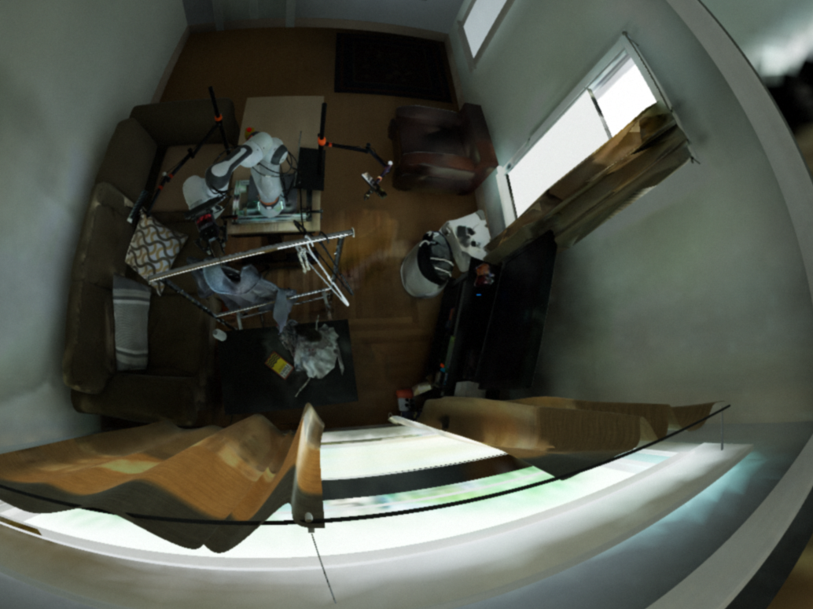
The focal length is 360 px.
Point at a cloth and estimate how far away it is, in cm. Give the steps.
Position in the image: (311, 356)
Opposite edges: (283, 345), (340, 353)
Span in pixels = √((340 - 283)² + (353 - 345)²) = 58 px
True span ≈ 37.9 cm
Depth = focal length · true span / span in pixels = 360 · 37.9 / 58 = 235.2 cm
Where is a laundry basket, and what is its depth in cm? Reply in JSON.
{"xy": [432, 273], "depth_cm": 266.0}
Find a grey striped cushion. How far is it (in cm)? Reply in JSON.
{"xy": [135, 357], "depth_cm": 184.2}
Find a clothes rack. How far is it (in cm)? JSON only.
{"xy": [241, 315], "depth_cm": 254.5}
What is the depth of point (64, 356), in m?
1.449
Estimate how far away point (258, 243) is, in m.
2.762
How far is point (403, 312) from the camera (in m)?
2.969
